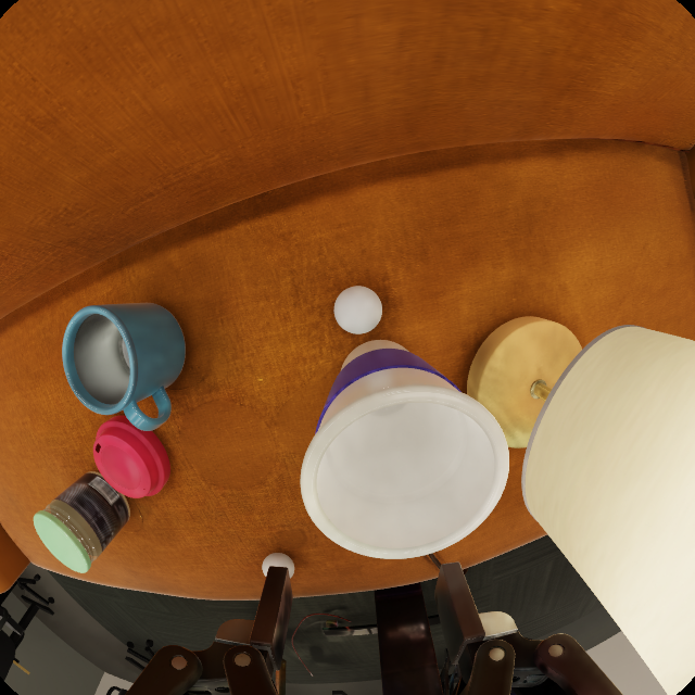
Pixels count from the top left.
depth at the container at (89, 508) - 25.4 cm.
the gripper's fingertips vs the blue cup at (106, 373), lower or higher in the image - Lower.
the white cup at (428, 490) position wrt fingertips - Right 3.9 cm / up 0.1 cm / forward 6.3 cm.
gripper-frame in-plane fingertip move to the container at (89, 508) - Left 29.1 cm / down 10.7 cm.
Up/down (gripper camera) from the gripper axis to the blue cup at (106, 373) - Up.
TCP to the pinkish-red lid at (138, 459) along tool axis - 15.1 cm.
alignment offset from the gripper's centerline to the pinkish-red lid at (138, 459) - Left 21.1 cm / down 4.2 cm.
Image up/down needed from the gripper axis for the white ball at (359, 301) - Up.
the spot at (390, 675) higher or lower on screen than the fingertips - Lower.
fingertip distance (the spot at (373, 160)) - 24.5 cm.
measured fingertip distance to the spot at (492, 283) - 24.5 cm.
